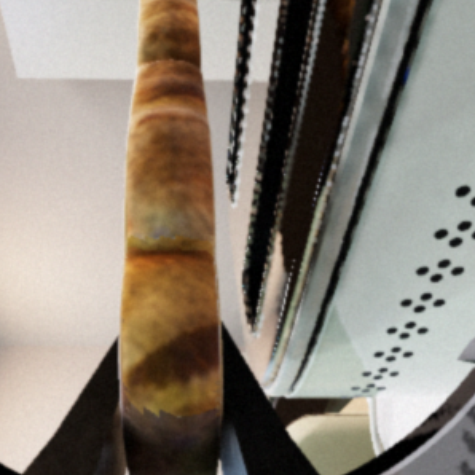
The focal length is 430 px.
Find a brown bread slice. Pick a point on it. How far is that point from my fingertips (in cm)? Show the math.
Where the fingertips would meet: pixel (175, 326), depth ≈ 11.6 cm
Brown bread slice: pixel (179, 450), depth ≈ 8.5 cm
Ahead = object depth - fingertip depth = 8.5 - 11.6 = -3.1 cm
Right of the fingertips ≈ 0.1 cm
Down from the fingertips ≈ 1.5 cm
Total distance = sqrt(ahead^2 + right^2 + down^2) = sqrt((-3.1)^2 + 0.1^2 + 1.5^2) = 3.4 cm
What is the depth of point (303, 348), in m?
0.157
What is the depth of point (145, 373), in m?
0.081
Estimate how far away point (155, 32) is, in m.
0.133
